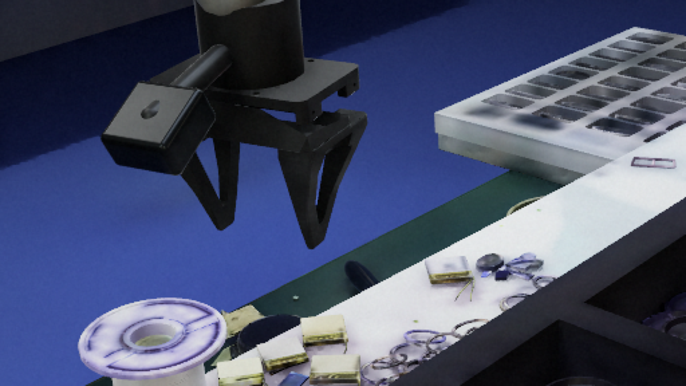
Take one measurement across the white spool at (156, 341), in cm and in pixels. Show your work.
Actual span ≈ 6.3 cm
Opposite edges: (79, 341), (224, 341)
Apparent span = 224 − 79 = 145 px
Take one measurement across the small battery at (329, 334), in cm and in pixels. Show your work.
Actual span ≈ 2.3 cm
Opposite edges: (302, 337), (346, 333)
Apparent span = √((346 − 302)² + (337 − 333)²) = 44 px
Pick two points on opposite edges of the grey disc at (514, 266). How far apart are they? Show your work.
Actual span ≈ 3.6 cm
Opposite edges: (475, 266), (540, 266)
Apparent span = 540 − 475 = 65 px
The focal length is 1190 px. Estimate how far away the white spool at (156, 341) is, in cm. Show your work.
Distance = focal length × actual span ÷ apparent span = 1190 × 6.3 ÷ 145 = 51.7 cm
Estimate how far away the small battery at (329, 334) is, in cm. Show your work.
Distance = focal length × actual span ÷ apparent span = 1190 × 2.3 ÷ 44 = 62.2 cm
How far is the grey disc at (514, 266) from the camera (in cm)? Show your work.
Distance = focal length × actual span ÷ apparent span = 1190 × 3.6 ÷ 65 = 65.9 cm
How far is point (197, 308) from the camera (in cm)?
52.9
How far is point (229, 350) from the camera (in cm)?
73.8
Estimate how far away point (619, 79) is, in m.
1.073
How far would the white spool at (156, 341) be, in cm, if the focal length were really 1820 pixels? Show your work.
Distance = focal length × actual span ÷ apparent span = 1820 × 6.3 ÷ 145 = 79.1 cm
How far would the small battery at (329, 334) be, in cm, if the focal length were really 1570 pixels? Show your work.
Distance = focal length × actual span ÷ apparent span = 1570 × 2.3 ÷ 44 = 82.1 cm
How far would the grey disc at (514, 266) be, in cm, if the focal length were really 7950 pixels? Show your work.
Distance = focal length × actual span ÷ apparent span = 7950 × 3.6 ÷ 65 = 440.3 cm
